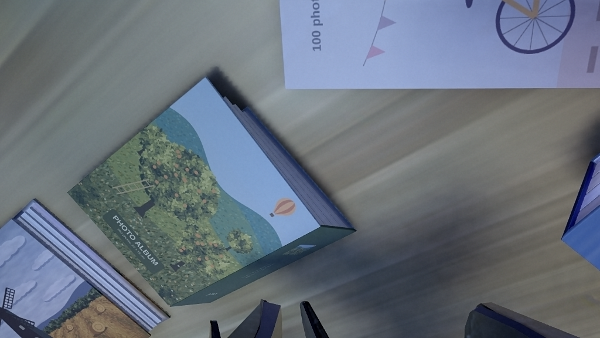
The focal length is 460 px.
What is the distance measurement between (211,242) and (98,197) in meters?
0.102

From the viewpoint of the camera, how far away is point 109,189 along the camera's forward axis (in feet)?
1.215

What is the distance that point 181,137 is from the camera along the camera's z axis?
32.9 cm

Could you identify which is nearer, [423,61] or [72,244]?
[423,61]

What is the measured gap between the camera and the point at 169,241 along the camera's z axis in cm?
37.6

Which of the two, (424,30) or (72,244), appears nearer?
(424,30)

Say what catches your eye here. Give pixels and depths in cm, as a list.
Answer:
- green garden photo album (197, 226): 36.1 cm

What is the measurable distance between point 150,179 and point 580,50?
0.293m

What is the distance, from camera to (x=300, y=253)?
14.88 inches

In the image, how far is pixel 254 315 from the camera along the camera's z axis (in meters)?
0.092

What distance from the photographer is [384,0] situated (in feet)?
0.793

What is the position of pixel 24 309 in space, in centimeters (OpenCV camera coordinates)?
(-27.6, 14.1, 46.1)

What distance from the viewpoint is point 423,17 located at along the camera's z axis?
0.241m

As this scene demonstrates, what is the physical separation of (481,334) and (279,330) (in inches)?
1.74

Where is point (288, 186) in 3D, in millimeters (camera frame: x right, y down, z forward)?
(-8, 12, 321)

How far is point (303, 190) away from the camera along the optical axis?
0.341 meters

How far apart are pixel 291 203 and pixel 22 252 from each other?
0.283m

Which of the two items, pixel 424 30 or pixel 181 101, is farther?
pixel 181 101
